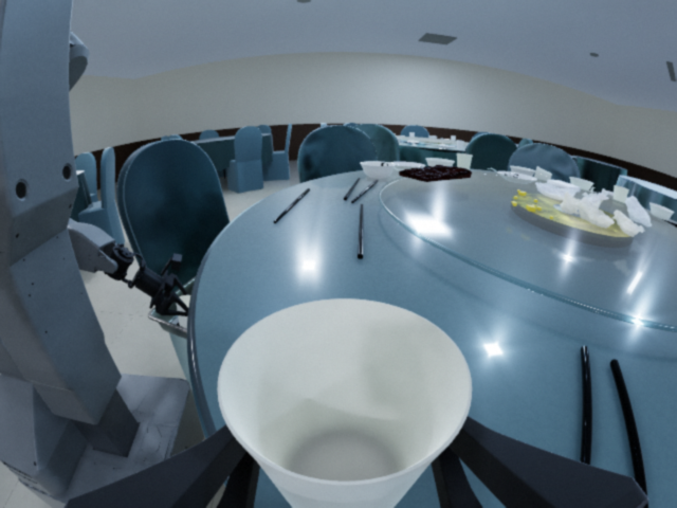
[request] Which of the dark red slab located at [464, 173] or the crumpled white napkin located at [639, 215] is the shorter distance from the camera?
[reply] crumpled white napkin
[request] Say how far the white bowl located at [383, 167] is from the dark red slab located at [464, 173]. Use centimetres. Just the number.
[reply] 25.4
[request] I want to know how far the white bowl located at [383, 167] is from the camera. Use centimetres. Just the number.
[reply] 93.2
